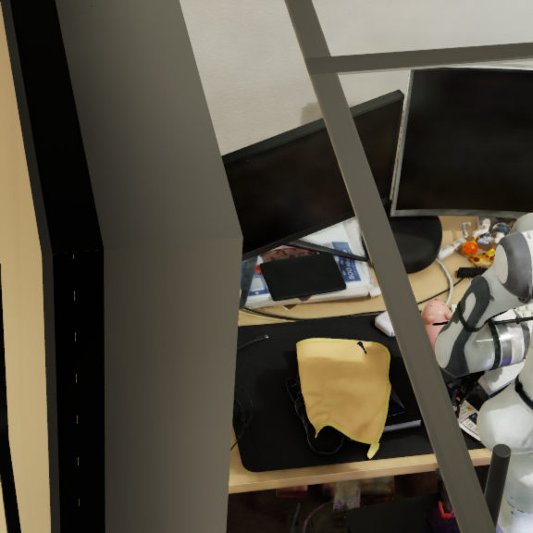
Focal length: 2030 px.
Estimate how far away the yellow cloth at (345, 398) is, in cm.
410.7
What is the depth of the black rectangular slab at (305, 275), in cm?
452.0
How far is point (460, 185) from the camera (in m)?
4.423
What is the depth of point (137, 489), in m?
2.202
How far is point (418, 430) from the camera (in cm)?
412.3
